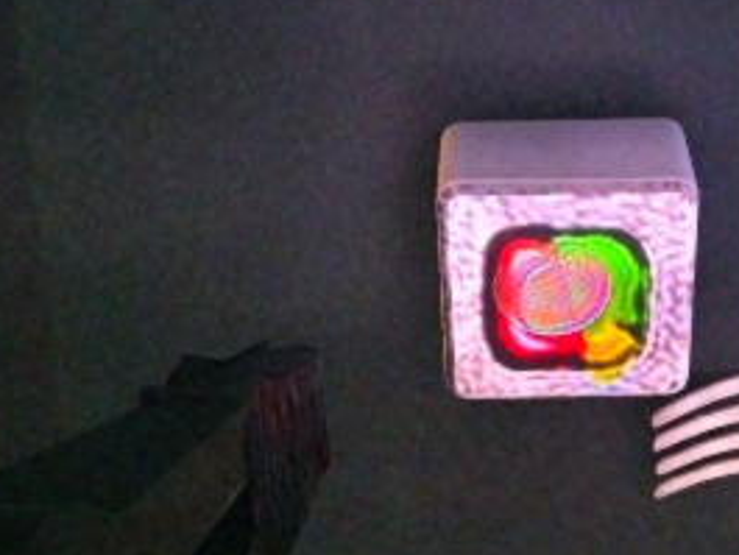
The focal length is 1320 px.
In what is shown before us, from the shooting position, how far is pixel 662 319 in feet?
0.632

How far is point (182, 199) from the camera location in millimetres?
214

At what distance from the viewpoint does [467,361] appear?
200 mm

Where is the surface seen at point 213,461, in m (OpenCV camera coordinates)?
(-0.014, 0.017, 0.124)

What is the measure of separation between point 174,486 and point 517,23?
103mm

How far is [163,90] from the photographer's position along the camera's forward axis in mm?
203

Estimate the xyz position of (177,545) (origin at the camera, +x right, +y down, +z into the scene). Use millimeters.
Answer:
(-16, 23, 115)

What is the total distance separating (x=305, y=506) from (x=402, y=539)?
0.355 ft

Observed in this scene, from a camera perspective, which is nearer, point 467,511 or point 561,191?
point 561,191

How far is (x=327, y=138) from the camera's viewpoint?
8.10 inches

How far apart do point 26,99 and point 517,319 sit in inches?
3.23

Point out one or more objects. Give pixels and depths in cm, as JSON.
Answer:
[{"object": "white sushi slice", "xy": [564, 310], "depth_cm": 19.3}]

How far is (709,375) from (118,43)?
0.112 meters

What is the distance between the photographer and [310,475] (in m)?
0.151

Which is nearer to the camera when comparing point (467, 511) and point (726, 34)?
point (726, 34)

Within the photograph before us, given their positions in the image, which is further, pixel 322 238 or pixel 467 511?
pixel 467 511

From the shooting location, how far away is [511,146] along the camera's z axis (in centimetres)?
19.2

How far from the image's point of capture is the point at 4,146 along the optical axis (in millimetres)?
213
